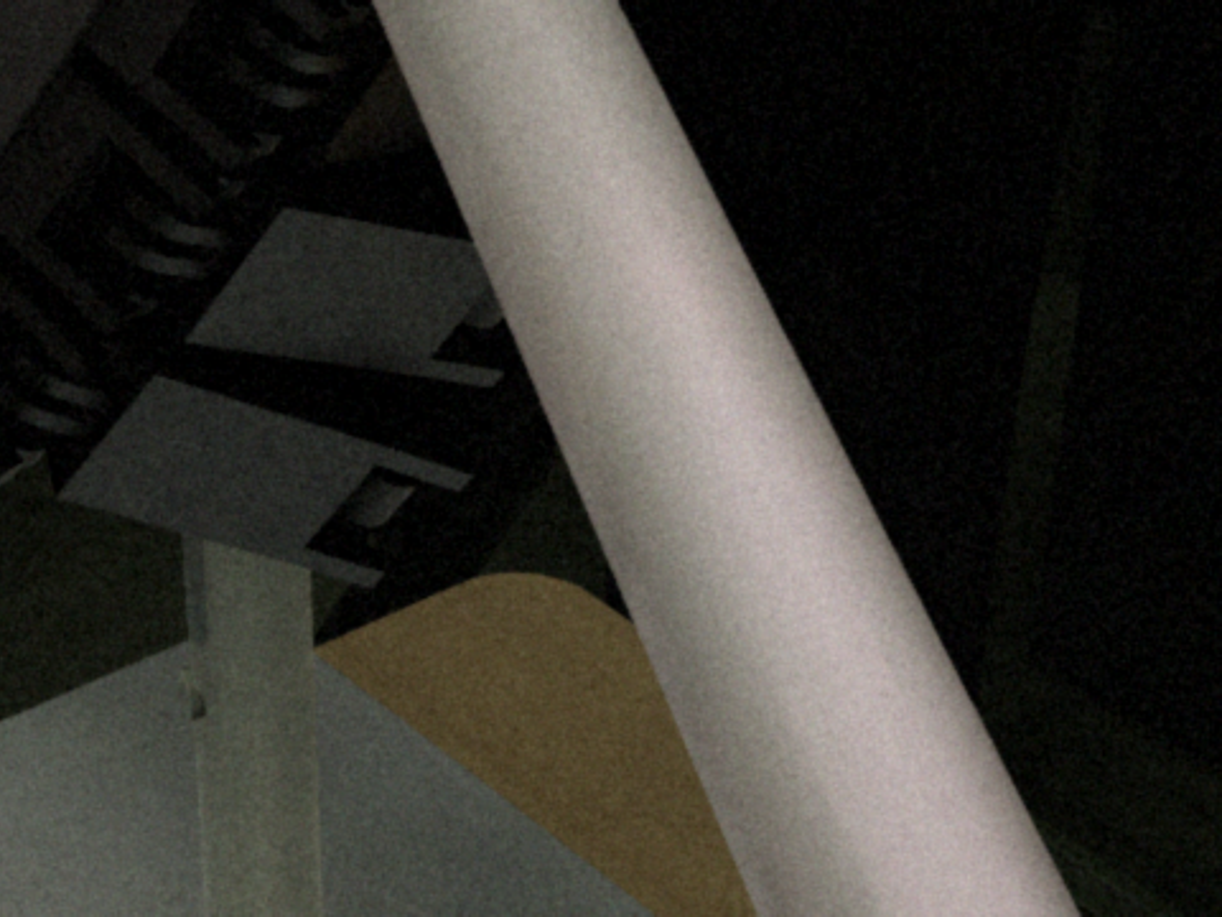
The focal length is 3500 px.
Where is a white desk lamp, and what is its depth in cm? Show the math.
Position in the image: (762, 676)
Edge pixels: (593, 524), (822, 410)
Span in pixels = sqrt((822 - 593)^2 + (524 - 410)^2) = 256 px
Actual span ≈ 2.3 cm
Depth = focal length * actual span / span in pixels = 3500 * 2.3 / 256 = 31.4 cm
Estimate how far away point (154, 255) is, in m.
0.444
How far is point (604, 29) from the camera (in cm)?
35.6
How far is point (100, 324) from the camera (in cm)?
44.4
